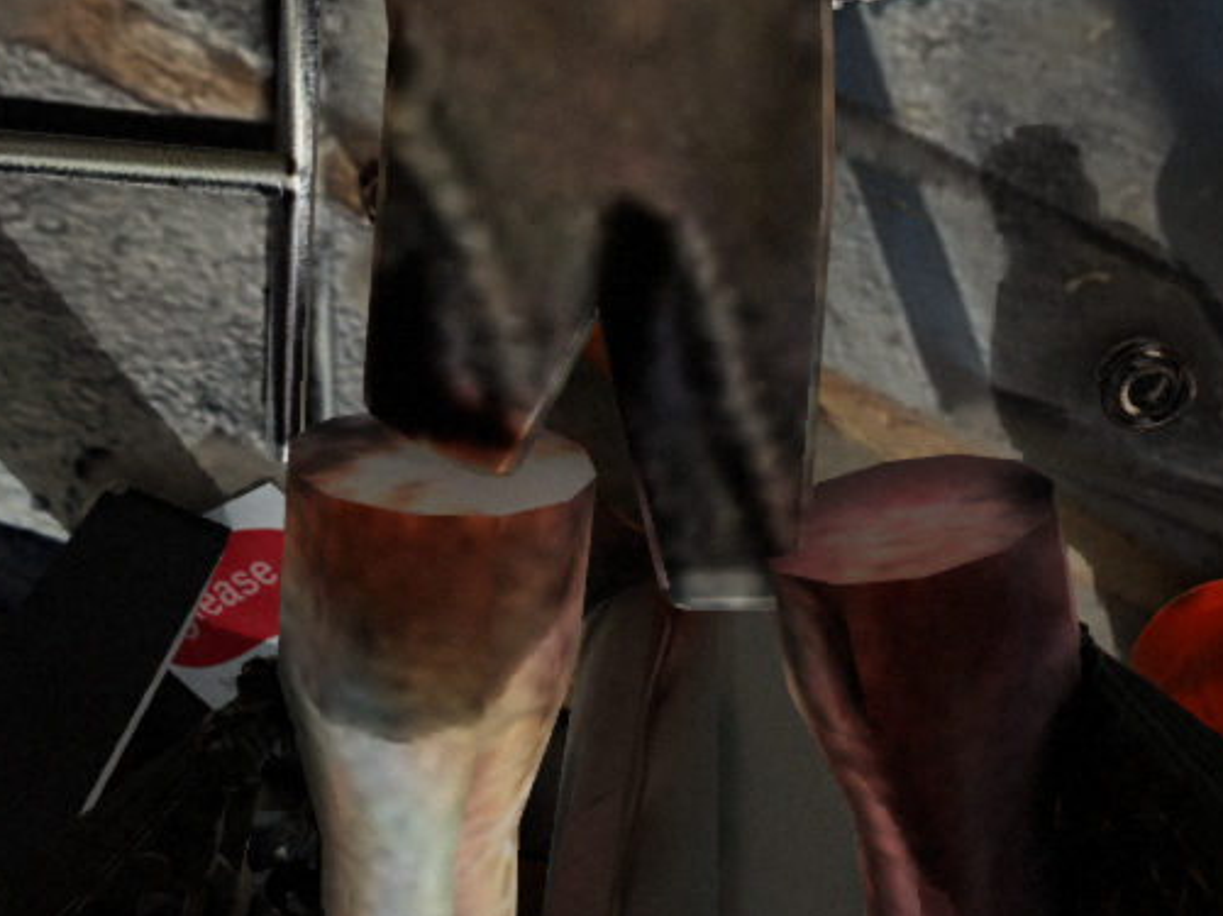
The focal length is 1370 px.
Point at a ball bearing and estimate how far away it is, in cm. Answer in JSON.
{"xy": [1170, 399], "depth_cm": 42.3}
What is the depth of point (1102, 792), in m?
0.083
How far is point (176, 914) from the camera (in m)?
0.068
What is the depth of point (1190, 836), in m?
0.067
